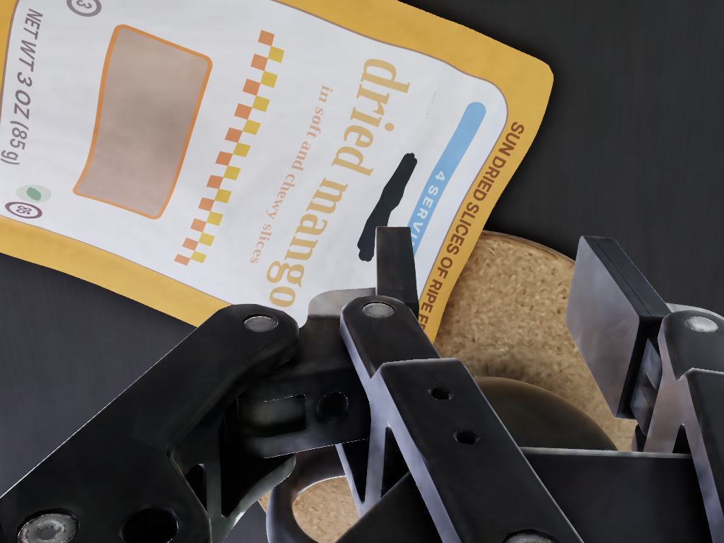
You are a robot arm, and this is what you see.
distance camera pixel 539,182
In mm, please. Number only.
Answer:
308
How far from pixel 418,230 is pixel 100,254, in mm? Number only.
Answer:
119
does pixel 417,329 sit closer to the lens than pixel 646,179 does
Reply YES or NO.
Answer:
YES.
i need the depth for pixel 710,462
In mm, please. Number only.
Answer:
90
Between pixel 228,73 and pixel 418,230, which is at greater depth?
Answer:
pixel 418,230
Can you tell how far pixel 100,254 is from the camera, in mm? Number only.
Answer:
291
